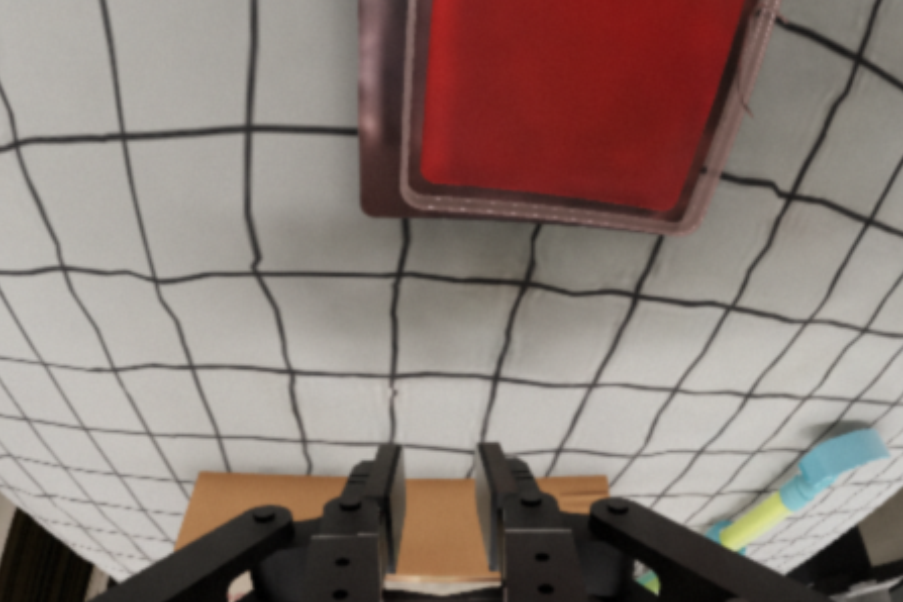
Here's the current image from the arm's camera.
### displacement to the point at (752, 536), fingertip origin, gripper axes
For the tool tip to get to the point at (752, 536), move it 7.5 in to the right, 3.8 in down and 4.1 in forward.

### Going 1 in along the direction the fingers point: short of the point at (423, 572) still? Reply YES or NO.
YES

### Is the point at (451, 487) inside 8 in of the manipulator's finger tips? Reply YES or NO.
YES

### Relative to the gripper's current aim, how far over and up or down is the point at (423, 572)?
The planar move that aligns the end effector with the point at (423, 572) is 0.3 in to the left and 2.6 in down.

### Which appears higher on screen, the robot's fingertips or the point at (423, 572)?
In the picture, the robot's fingertips appear higher than the point at (423, 572).

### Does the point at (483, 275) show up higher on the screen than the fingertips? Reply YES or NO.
YES.

